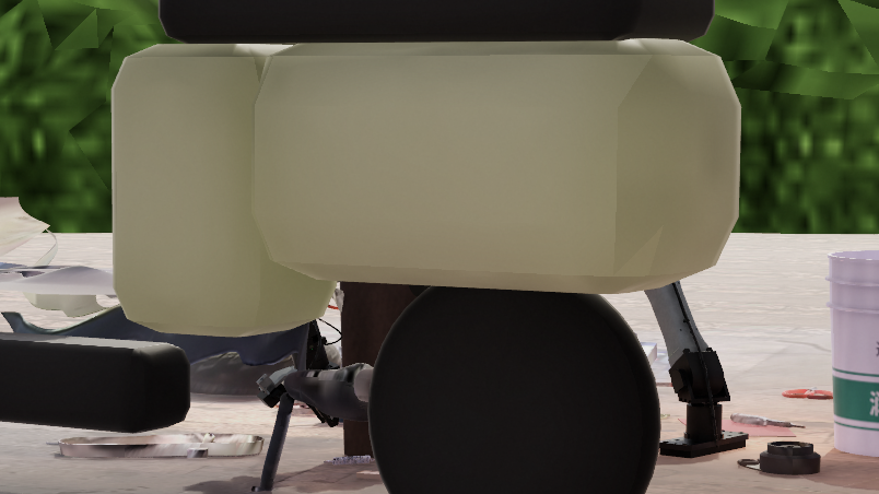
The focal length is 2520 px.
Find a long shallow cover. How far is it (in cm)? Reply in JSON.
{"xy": [183, 443], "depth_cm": 443.6}
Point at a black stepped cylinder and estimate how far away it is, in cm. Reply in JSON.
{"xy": [789, 459], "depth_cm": 413.2}
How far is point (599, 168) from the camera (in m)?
3.009
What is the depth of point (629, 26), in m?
3.014
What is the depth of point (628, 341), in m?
3.168
